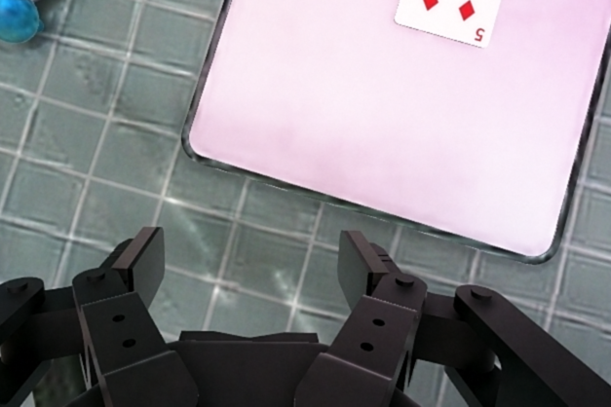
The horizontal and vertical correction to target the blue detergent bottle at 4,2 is 129 millimetres to the left and 106 millimetres up.
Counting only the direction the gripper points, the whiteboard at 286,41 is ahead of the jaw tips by 101 millimetres.
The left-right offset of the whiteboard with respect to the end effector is 20 millimetres to the right.
